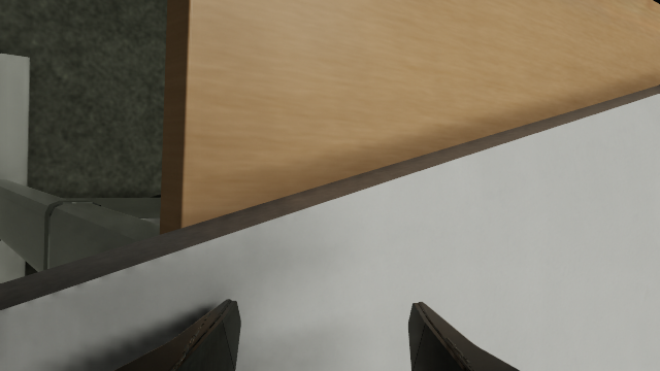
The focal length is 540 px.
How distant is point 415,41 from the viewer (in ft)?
0.74

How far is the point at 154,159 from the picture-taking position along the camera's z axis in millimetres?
817

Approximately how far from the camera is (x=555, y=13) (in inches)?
11.60

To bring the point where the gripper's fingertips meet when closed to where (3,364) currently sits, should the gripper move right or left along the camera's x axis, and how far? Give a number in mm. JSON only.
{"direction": "left", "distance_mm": 70}

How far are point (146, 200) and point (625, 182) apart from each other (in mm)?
441

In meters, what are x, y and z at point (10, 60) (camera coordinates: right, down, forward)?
(-0.394, -0.155, 0.665)

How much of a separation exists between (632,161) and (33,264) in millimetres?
445

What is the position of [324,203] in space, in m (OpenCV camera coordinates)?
(-0.002, 0.006, 0.172)

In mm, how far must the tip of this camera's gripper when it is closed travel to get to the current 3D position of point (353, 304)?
43

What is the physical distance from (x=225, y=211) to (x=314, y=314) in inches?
1.73

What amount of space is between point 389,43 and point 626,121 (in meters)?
0.17

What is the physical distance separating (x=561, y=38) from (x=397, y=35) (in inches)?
5.17

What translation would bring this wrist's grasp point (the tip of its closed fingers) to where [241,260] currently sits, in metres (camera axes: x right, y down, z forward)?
(-0.024, -0.008, 0.011)

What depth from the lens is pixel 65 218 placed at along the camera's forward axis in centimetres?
35.3

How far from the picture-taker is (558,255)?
0.889ft

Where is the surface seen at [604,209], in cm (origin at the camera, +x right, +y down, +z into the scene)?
(15.3, 1.4, 30.1)

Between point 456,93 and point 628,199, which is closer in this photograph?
point 456,93

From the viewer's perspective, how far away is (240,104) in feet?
0.58

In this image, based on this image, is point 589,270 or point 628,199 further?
point 628,199

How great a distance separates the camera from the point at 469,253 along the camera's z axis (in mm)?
223

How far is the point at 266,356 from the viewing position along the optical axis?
0.16 meters

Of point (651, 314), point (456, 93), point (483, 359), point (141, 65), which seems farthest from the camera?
point (141, 65)

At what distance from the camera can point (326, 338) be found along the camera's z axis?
6.96 inches

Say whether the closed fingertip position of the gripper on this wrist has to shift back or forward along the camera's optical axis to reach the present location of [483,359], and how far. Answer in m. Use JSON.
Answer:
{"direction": "back", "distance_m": 0.043}

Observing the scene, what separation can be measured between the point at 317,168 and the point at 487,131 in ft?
0.35

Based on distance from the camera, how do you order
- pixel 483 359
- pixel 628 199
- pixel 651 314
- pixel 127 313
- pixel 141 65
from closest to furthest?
pixel 483 359 < pixel 127 313 < pixel 628 199 < pixel 651 314 < pixel 141 65

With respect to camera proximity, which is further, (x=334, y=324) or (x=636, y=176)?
(x=636, y=176)
